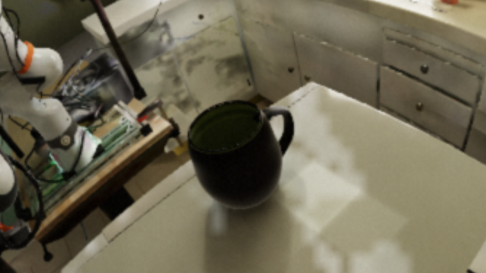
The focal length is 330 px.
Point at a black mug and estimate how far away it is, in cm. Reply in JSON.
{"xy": [236, 150], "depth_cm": 33.0}
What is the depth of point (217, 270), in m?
0.365
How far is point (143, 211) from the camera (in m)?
0.453
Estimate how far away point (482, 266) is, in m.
0.571
